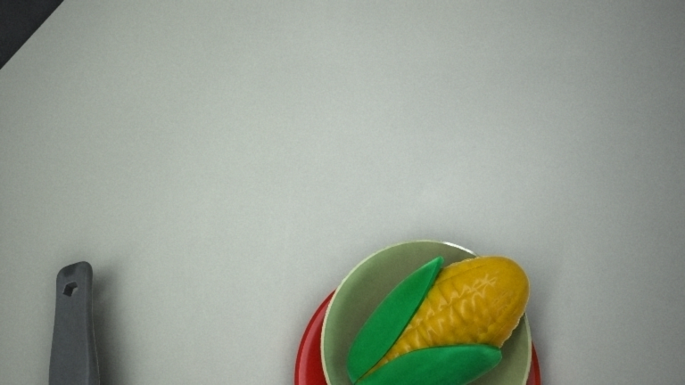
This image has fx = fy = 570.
**Work out how far the frying pan at pixel <76, 313> is from the camera's viewpoint.**
26.8 centimetres

**What is the direct line distance between the frying pan at pixel <76, 313> and the toy corn at pixel <469, 315>?**
18.3 centimetres

**Depth to the spot at <636, 195>, please.**
27.6 centimetres

